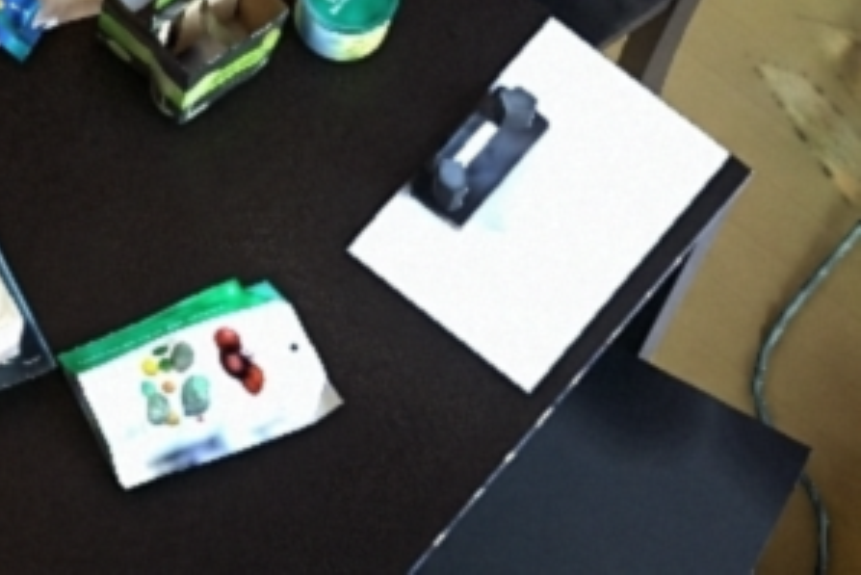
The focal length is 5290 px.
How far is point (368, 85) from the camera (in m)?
4.689
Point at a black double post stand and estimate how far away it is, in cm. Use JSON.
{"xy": [446, 183], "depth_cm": 459.3}
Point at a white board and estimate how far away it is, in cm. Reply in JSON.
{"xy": [492, 301], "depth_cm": 460.0}
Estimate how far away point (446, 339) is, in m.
4.585
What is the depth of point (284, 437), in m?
4.529
